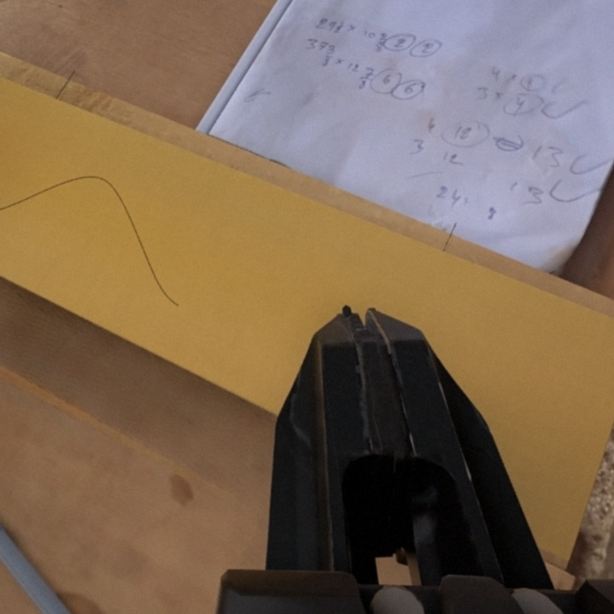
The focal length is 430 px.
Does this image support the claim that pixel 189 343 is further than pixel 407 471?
Yes

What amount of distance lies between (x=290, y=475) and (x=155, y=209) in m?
0.11

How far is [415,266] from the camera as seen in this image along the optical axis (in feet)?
0.45

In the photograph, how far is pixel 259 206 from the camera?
14.5cm

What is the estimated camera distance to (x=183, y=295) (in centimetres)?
13.8

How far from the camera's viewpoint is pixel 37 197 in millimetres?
150

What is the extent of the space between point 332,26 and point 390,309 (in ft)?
0.56

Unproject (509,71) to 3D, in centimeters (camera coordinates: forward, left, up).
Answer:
(21.5, -9.6, 11.2)

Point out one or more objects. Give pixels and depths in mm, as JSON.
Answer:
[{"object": "pen", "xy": [20, 569], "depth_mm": 165}]

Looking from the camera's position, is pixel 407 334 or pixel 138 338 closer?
pixel 407 334

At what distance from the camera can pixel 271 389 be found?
0.421ft

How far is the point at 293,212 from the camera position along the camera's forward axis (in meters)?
0.14

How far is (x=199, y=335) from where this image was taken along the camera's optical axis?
134 millimetres

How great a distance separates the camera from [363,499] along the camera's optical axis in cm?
6.1

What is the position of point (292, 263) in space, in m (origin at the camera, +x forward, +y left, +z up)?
(0.139, 0.005, 0.014)

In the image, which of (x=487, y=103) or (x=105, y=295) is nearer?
(x=105, y=295)

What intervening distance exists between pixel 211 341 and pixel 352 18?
0.625 feet

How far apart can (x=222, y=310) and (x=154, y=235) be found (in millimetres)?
36
